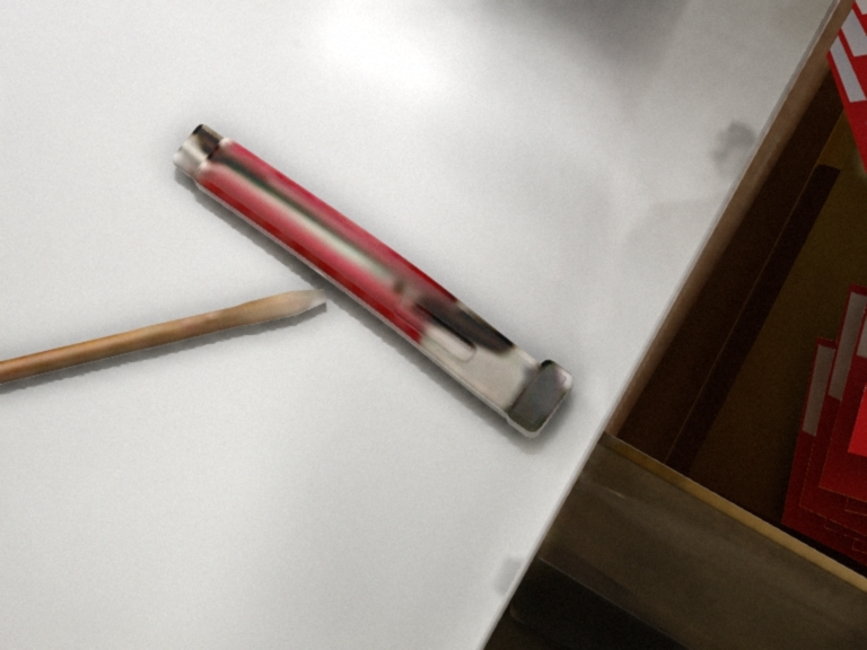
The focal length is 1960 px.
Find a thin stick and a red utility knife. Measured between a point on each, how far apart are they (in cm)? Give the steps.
Thin stick: pixel (193, 326), depth ≈ 59.6 cm
Red utility knife: pixel (273, 212), depth ≈ 60.1 cm
Offset across the image ≈ 4.2 cm
Depth offset = 60.1 − 59.6 = 0.5 cm
Total distance = √(offset across the image² + depth offset²) = √(4.2² + 0.5²) = 4.2 cm
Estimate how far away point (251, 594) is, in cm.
58.2
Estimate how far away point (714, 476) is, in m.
0.857
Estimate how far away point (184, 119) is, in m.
0.620
